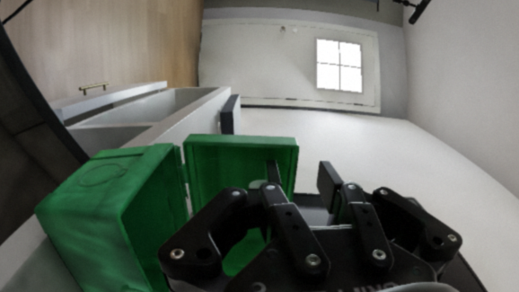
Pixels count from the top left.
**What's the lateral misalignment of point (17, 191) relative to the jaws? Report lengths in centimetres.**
Left by 33.9 cm

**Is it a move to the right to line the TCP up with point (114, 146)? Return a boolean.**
False

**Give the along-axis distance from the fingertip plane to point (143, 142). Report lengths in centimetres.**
7.0 cm

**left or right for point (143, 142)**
Left

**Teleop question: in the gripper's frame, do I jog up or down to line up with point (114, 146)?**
Down

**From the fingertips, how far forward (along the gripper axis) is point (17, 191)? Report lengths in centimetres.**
1.4 cm

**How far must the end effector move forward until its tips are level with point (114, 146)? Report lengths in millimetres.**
146 mm

